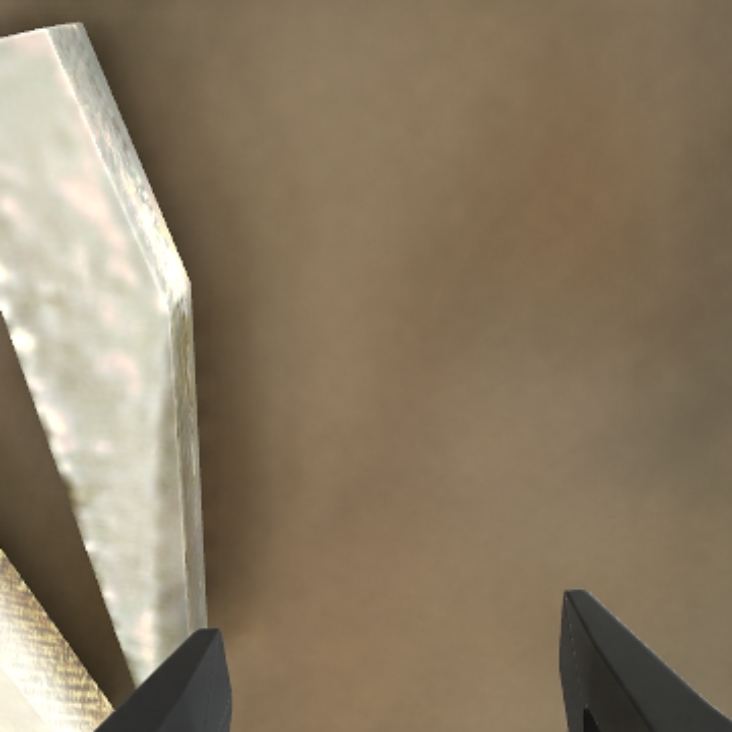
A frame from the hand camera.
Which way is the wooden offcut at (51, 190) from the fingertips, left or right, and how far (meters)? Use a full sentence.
The off-center distance of the wooden offcut at (51, 190) from the gripper centerline is 0.046 meters to the left.

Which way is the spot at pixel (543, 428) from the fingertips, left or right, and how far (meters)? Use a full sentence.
The off-center distance of the spot at pixel (543, 428) from the gripper centerline is 0.028 meters to the right.

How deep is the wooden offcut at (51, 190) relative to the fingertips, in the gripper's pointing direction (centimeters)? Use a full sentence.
Along where the gripper points, the separation between its tips and the wooden offcut at (51, 190) is 3.5 centimeters.

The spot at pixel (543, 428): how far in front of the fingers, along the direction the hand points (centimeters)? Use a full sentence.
The along-axis distance from the fingertips to the spot at pixel (543, 428) works out to 4.7 centimeters.

